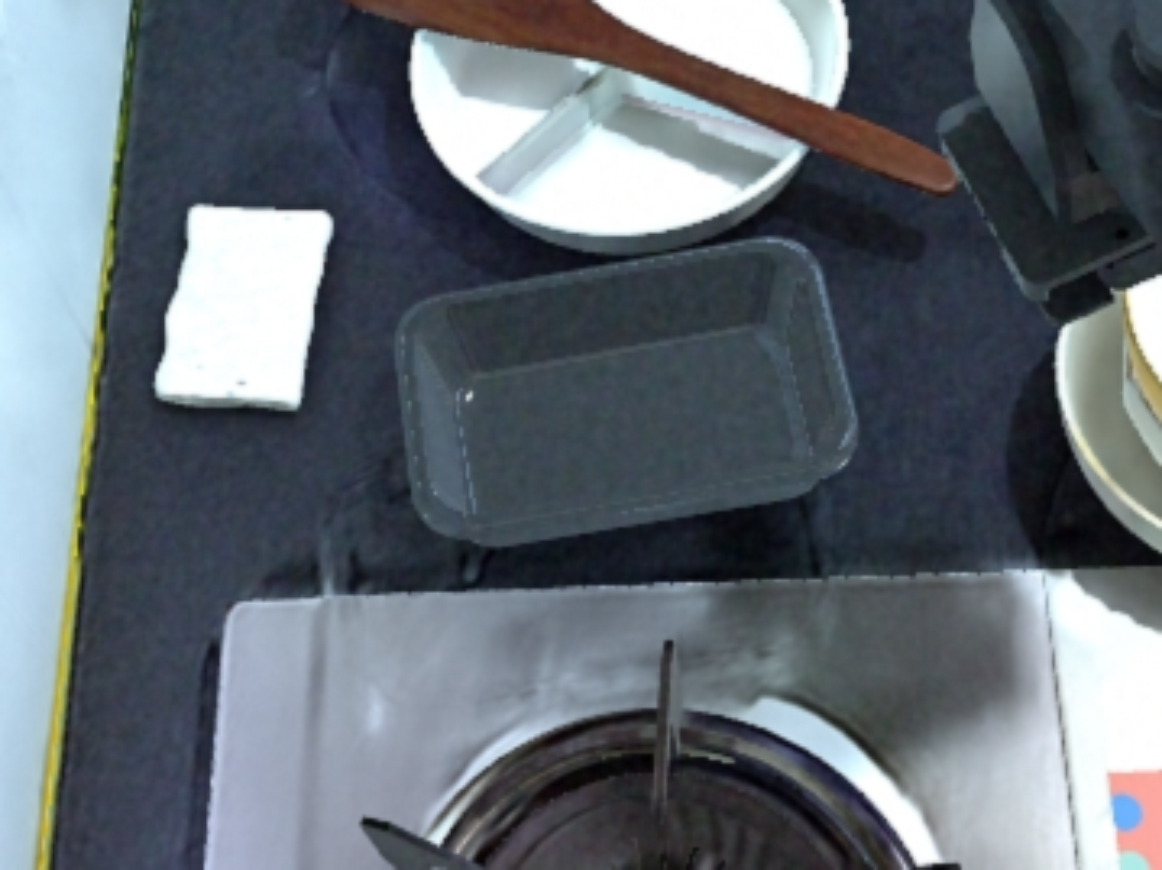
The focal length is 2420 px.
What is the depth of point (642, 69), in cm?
106.5
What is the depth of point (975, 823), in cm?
90.4
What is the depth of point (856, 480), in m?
0.997
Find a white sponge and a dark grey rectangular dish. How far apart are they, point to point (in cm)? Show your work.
White sponge: pixel (224, 308), depth ≈ 107.4 cm
Dark grey rectangular dish: pixel (480, 367), depth ≈ 104.2 cm
Offset across the image ≈ 11.5 cm
Depth offset = 107.4 - 104.2 = 3.2 cm
Total distance = sqrt(offset across the image^2 + depth offset^2) = sqrt(11.5^2 + 3.2^2) = 11.9 cm
